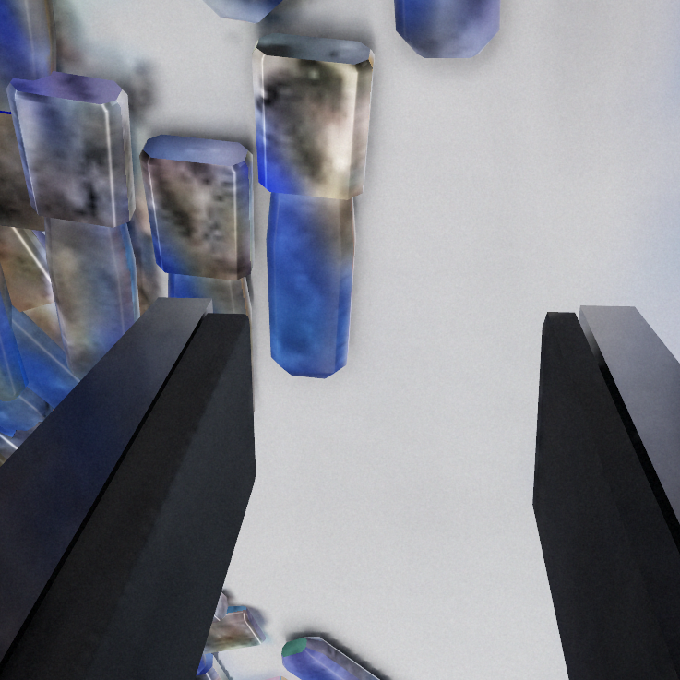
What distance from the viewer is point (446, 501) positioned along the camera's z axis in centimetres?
17.4

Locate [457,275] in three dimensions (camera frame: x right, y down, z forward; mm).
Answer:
(16, -9, 137)

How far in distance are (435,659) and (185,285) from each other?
0.384ft

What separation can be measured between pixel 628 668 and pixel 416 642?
0.174 meters

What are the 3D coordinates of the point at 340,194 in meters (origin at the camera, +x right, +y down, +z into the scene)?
(0.000, -0.018, 0.121)

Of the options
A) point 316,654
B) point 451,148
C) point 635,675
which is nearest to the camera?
point 635,675

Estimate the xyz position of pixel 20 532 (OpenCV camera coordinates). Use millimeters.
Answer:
(-14, 9, 46)

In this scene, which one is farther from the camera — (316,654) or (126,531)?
(316,654)

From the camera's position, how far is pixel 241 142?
0.413 feet

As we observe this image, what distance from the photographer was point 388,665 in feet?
0.718

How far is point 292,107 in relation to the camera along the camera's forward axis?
0.113 metres

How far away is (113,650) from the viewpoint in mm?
41

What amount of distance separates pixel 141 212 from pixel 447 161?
42 millimetres

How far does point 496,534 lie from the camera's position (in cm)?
17.9

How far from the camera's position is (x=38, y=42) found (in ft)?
0.376

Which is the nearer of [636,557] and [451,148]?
[636,557]

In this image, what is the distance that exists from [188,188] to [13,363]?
0.046 metres

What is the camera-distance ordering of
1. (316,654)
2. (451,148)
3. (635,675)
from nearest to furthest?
1. (635,675)
2. (451,148)
3. (316,654)

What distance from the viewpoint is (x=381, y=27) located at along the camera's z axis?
0.112 metres

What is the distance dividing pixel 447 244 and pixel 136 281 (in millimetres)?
43

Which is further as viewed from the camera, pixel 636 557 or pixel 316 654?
pixel 316 654

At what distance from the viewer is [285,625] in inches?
8.32
